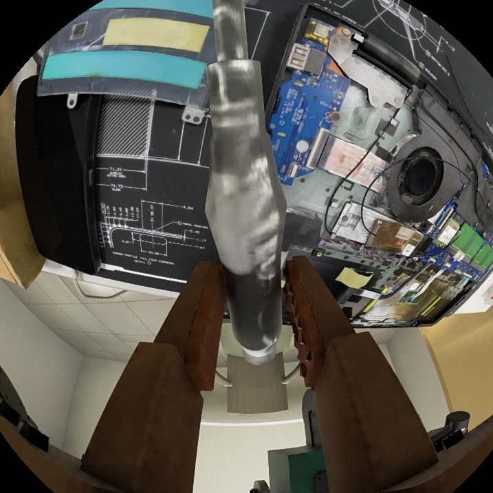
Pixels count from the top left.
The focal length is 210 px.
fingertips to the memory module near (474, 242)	0.237 m
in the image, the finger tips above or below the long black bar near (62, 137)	below
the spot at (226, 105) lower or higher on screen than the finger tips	higher
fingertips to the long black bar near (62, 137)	0.136 m
